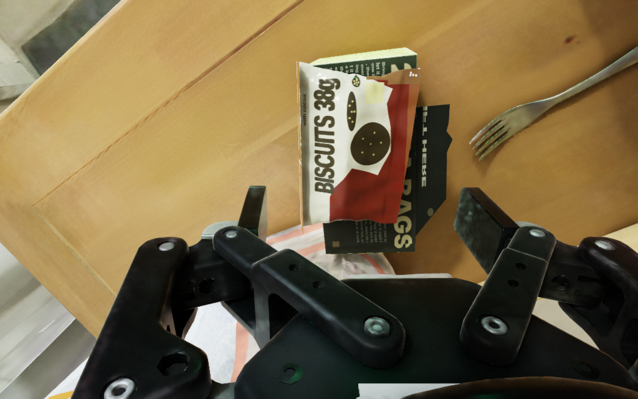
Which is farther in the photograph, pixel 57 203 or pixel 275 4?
pixel 57 203

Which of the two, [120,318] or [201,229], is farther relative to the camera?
[201,229]

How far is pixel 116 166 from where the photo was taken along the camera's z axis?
0.374 m

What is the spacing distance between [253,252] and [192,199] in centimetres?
29.0

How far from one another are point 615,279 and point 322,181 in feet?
0.486

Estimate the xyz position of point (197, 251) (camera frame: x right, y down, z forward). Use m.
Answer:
(-0.038, 0.016, 0.117)

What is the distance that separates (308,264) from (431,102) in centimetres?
24.9

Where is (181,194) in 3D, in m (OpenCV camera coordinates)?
(-0.139, -0.005, 0.376)

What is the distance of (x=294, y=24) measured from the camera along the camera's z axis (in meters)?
0.297

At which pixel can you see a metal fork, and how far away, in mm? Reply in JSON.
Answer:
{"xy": [534, 111], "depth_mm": 294}

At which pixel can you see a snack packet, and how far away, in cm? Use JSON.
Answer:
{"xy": [358, 168], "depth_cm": 22.0}

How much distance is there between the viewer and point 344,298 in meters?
0.086

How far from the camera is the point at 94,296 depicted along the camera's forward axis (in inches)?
17.79

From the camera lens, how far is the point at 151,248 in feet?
0.355

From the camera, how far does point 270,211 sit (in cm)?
36.9

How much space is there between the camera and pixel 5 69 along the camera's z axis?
4.004 feet

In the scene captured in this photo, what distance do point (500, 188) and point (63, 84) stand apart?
410mm

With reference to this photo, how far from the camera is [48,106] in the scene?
357 mm

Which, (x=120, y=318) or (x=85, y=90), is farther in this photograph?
(x=85, y=90)
